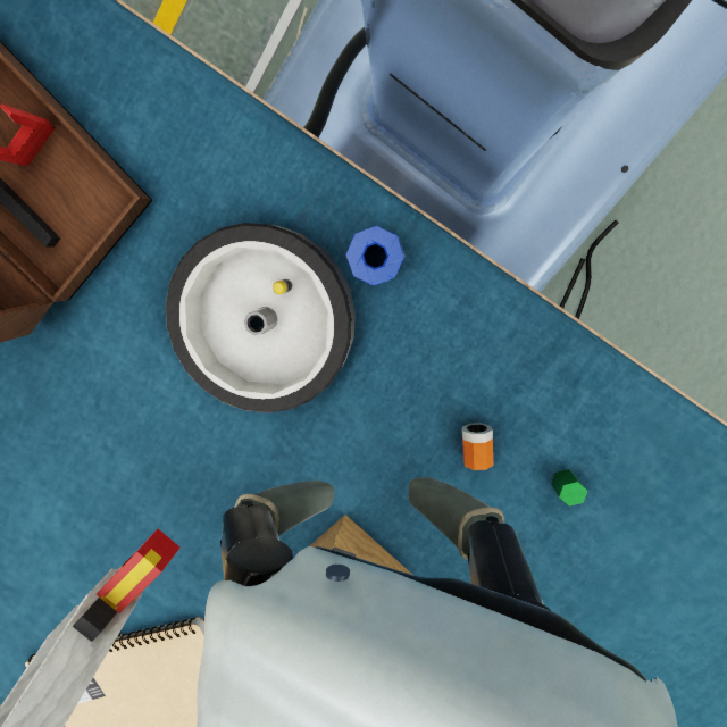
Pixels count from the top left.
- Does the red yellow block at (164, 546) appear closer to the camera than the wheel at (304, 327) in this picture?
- yes
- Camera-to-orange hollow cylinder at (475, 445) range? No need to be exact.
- 13 inches
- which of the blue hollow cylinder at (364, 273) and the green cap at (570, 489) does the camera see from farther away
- the green cap
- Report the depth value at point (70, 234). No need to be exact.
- 13 inches
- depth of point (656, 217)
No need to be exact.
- 40 inches
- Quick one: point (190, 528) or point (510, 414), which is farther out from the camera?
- point (190, 528)
